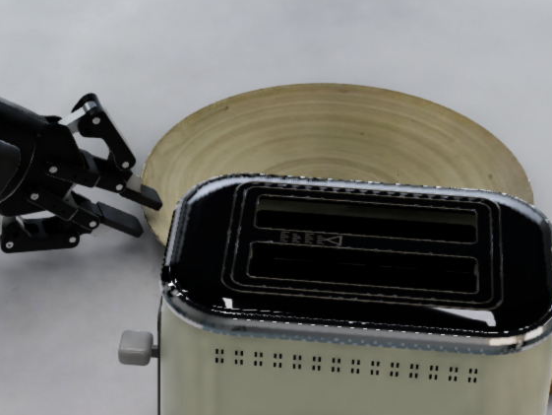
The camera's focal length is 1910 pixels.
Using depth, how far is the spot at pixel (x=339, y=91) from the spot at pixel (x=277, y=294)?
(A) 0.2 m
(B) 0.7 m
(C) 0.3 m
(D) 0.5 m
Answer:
(D) 0.5 m
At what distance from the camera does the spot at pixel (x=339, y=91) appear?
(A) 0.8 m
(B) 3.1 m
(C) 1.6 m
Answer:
(C) 1.6 m
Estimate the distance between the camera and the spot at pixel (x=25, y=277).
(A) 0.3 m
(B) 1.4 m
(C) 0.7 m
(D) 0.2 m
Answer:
(B) 1.4 m
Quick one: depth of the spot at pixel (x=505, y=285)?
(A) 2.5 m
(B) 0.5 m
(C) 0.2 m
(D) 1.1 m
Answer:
(D) 1.1 m
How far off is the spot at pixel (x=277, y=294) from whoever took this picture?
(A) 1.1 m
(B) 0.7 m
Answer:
(A) 1.1 m
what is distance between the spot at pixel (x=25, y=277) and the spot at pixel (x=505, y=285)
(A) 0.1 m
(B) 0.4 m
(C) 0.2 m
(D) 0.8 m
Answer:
(B) 0.4 m
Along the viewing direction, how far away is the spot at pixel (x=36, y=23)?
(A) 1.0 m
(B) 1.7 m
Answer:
(B) 1.7 m
